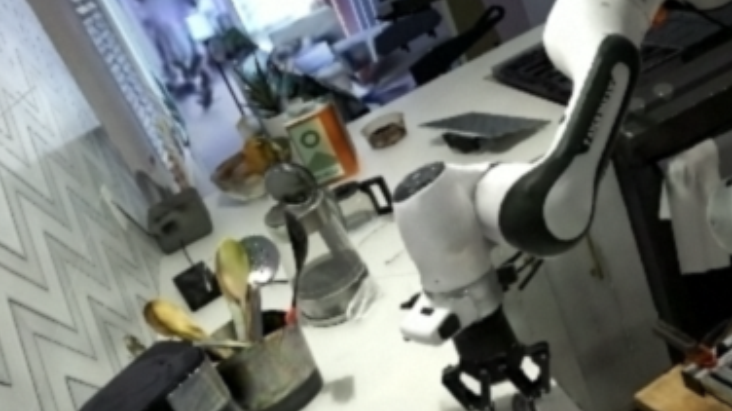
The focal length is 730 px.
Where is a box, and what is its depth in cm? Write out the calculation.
Position in the image: (322, 147)
Edge pixels: (305, 103), (339, 180)
Apparent size = √((339 - 305)² + (180 - 103)²) = 84 px
Physical size ≈ 24.1 cm
Distance from the camera = focal length × physical size / apparent size = 730 × 24.1 / 84 = 209.4 cm
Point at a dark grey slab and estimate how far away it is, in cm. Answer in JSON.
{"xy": [470, 139], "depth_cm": 176.5}
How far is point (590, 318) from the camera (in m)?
1.850
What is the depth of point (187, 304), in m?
1.720
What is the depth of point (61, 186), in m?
1.560
